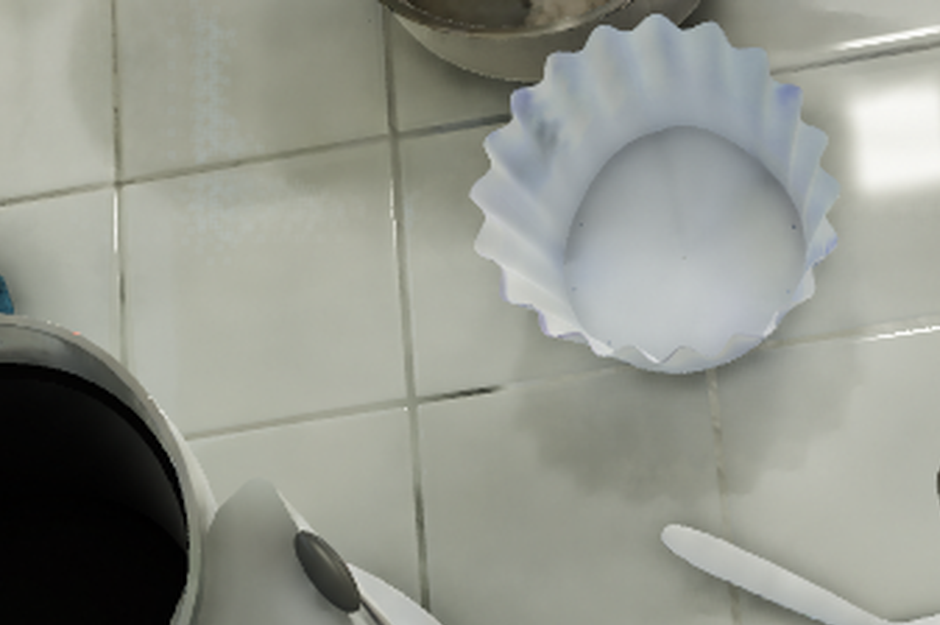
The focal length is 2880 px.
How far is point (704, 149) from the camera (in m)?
1.075
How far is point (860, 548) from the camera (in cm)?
102.2
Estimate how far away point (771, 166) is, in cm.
106.8
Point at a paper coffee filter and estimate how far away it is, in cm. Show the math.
Pixel: (651, 132)
Endpoints: (513, 113), (814, 280)
Size in pixels = √((814 - 513)² + (280 - 113)²) = 344 px
Actual size ≈ 12.4 cm
Distance = focal length × actual size / size in pixels = 2880 × 12.4 / 344 = 103.8 cm
